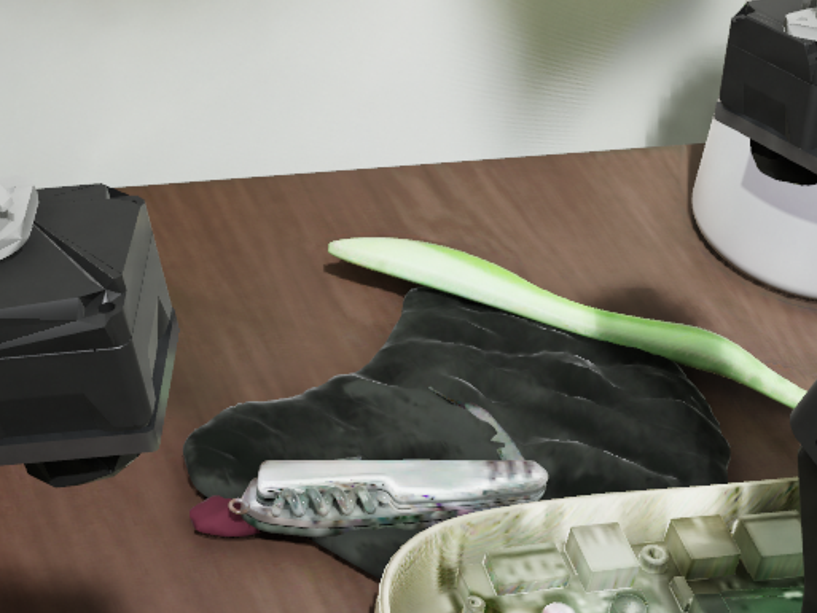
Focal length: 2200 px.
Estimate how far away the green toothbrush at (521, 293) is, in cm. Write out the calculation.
Actual size ≈ 12.4 cm
Edges: (353, 238), (794, 384)
Size in pixels = √((794 − 353)² + (384 − 238)²) = 465 px
Distance from the camera = focal length × actual size ÷ size in pixels = 2200 × 12.4 ÷ 465 = 58.7 cm
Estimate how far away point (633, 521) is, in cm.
52.6
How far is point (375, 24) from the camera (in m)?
0.73
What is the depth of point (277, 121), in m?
0.73
